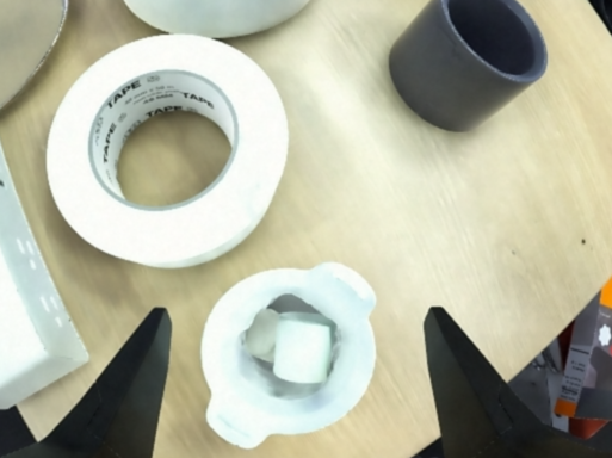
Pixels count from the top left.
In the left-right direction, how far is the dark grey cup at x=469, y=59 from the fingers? For the dark grey cup at x=469, y=59: 0.102m right.
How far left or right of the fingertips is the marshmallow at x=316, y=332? Best guess: 0.010m right.
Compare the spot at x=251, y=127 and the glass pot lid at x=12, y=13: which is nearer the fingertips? The spot at x=251, y=127 is the nearer one.
